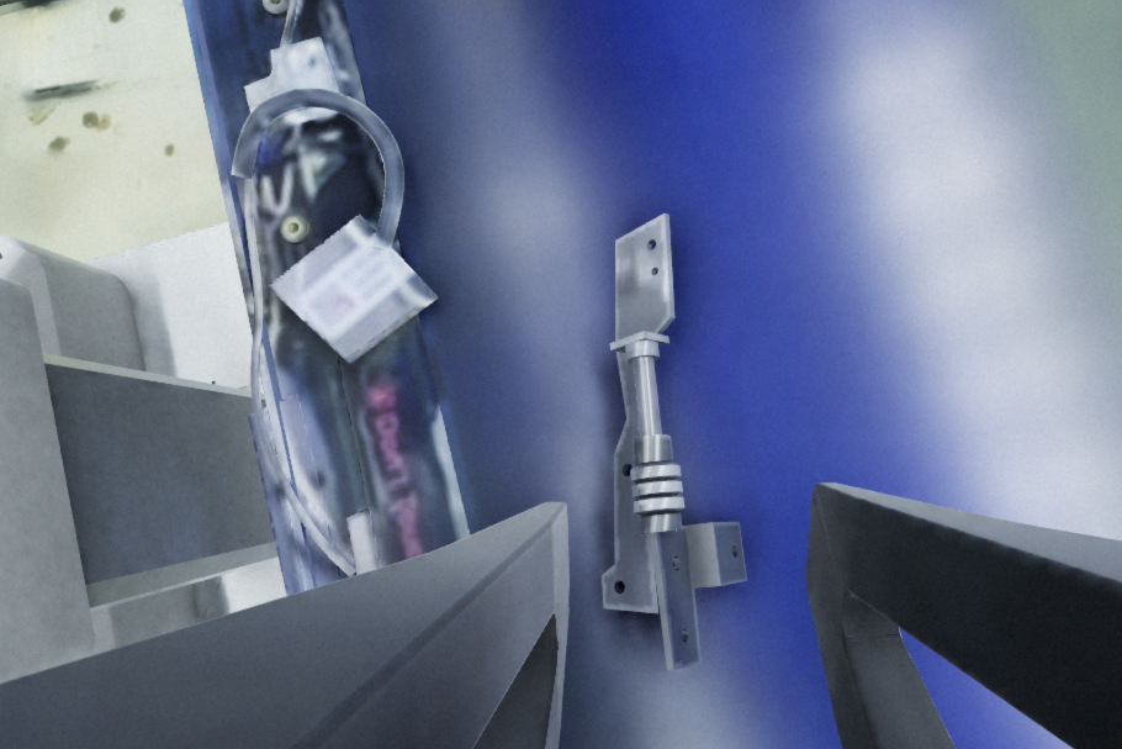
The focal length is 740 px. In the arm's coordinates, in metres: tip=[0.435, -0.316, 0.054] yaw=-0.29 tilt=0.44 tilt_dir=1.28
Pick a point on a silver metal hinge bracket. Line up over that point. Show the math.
Silver metal hinge bracket: at (649, 562)
Spot straight below the gripper: (672, 523)
Gap right in the picture ≈ -0.004 m
Gap up in the picture ≈ -0.007 m
Picture right, in the arm's axes = (cos(yaw), sin(yaw)) = (cos(-0.29), sin(-0.29)) = (0.958, -0.286)
Picture up, in the arm's axes = (-sin(yaw), cos(yaw)) = (0.286, 0.958)
Move = gap right × picture right + gap up × picture up = -0.004 × (0.958, -0.286) + (-0.007) × (0.286, 0.958) = (-0.006, -0.006) m
Goal = tip + move = (0.435, -0.316) + (-0.006, -0.006) = (0.429, -0.322) m
Distance to move = √((-0.006)² + (-0.006)²) = 0.008 m
Lined up to begin with (within 0.02 m)? 0.008 < 0.02, so yes
